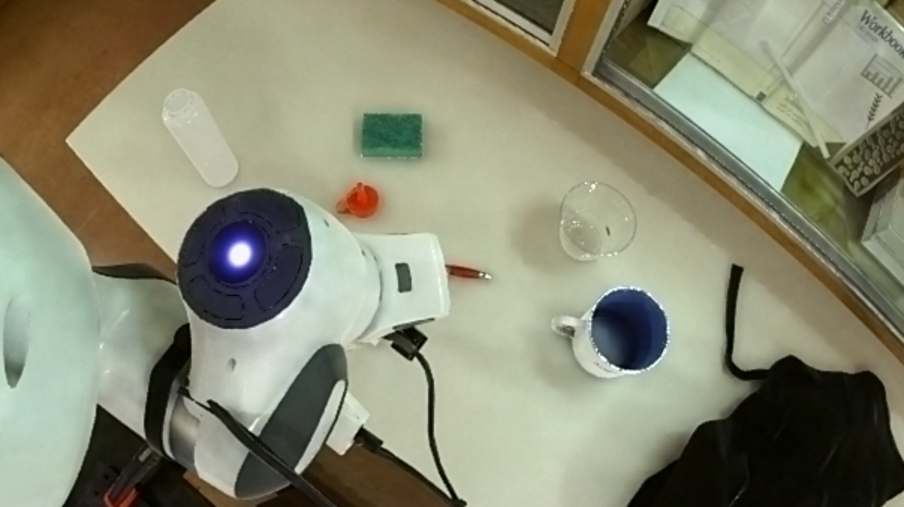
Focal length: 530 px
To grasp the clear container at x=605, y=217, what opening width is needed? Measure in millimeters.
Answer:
99
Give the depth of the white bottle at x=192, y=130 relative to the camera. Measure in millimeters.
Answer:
511
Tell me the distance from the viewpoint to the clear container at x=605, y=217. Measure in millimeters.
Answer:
671
